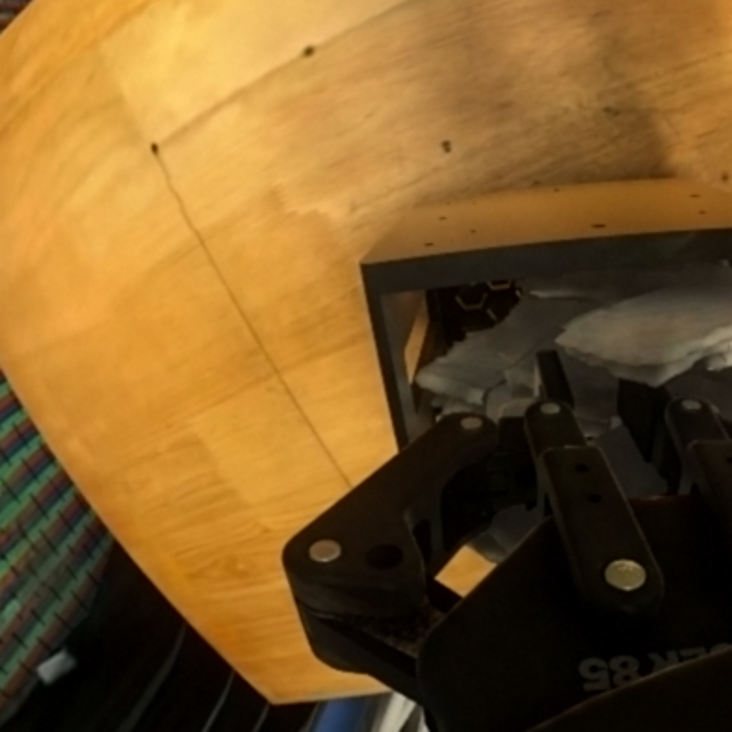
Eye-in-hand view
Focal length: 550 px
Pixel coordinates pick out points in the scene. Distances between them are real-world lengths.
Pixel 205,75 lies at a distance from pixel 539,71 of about 172 mm.
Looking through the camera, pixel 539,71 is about 227 mm away.
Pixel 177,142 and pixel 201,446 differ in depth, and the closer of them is pixel 177,142.
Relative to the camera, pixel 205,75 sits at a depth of 259 mm.
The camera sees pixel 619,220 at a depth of 145 mm.
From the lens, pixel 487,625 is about 71 mm away.
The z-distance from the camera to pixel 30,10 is 258 mm.
